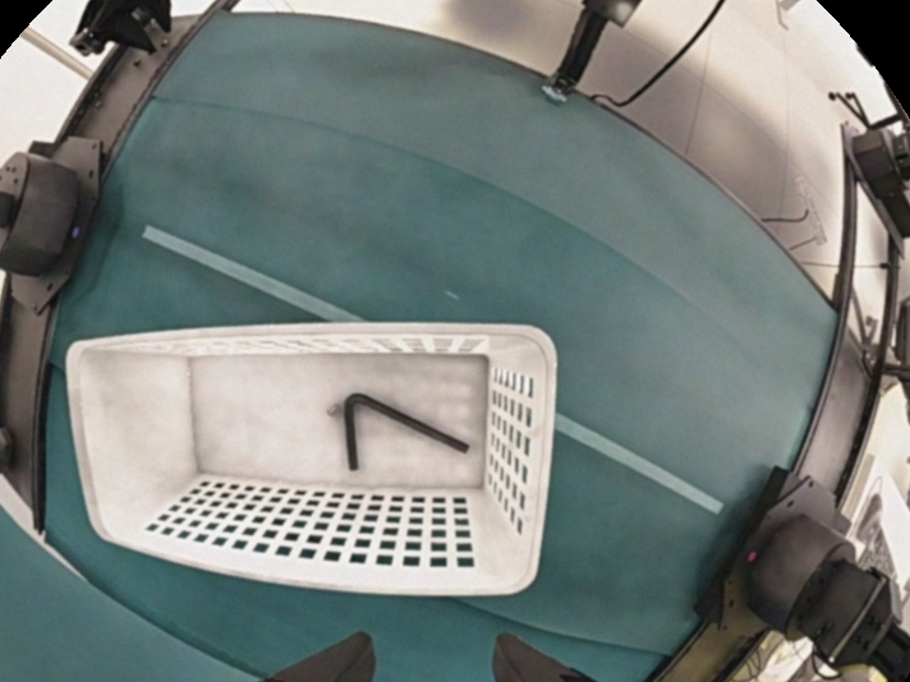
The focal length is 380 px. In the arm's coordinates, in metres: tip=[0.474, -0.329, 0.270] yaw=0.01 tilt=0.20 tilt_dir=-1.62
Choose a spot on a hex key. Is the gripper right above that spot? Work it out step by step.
Hex key: at (353, 399)
Going straight down, the gripper lands at: (437, 436)
Offset right in the image ~ -0.063 m
Offset up in the image ~ 0.029 m
Image right, in the arm's axes = (cos(yaw), sin(yaw)) = (cos(0.01), sin(0.01)) = (1.000, 0.010)
Image up, in the arm's axes = (-sin(yaw), cos(yaw)) = (-0.010, 1.000)
Move = offset right * image right + offset up * image up = -0.063 * (1.000, 0.010) + 0.029 * (-0.010, 1.000) = (-0.063, 0.028) m
Goal = tip + move = (0.474, -0.329) + (-0.063, 0.028) = (0.411, -0.301) m
Length of the move = sqrt((-0.063)**2 + 0.028**2) = 0.069 m
Lined up (within 0.02 m)? 0.069 >= 0.02, so no
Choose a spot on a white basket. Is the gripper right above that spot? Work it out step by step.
White basket: at (277, 391)
Going straight down, the gripper lands at: (437, 436)
Offset right in the image ~ -0.129 m
Offset up in the image ~ 0.034 m
Image right, in the arm's axes = (cos(yaw), sin(yaw)) = (cos(0.01), sin(0.01)) = (1.000, 0.010)
Image up, in the arm's axes = (-sin(yaw), cos(yaw)) = (-0.010, 1.000)
Move = offset right * image right + offset up * image up = -0.129 * (1.000, 0.010) + 0.034 * (-0.010, 1.000) = (-0.129, 0.033) m
Goal = tip + move = (0.474, -0.329) + (-0.129, 0.033) = (0.345, -0.296) m
Length of the move = sqrt((-0.129)**2 + 0.033**2) = 0.133 m
Lined up (within 0.02 m)? 0.133 >= 0.02, so no
